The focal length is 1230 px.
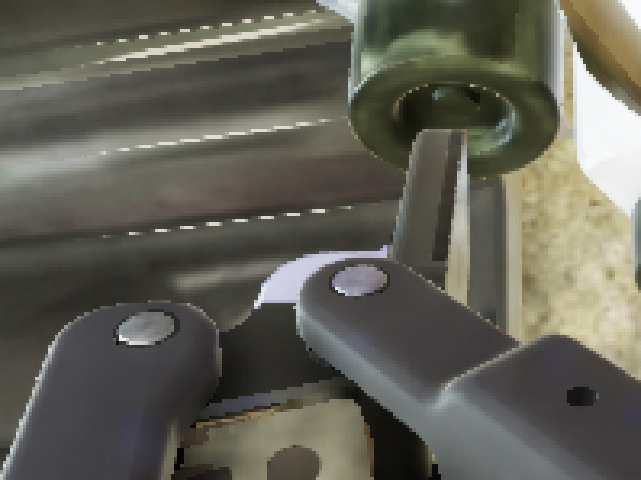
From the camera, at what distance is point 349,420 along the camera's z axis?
11.3 cm

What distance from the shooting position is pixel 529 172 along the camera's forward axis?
573mm

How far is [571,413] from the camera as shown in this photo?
0.089 m

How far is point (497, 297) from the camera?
461 mm

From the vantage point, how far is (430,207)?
0.134 meters

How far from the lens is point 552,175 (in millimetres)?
567

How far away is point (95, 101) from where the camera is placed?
520mm

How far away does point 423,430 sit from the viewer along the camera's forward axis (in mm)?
101

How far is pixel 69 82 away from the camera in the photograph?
1.743 feet
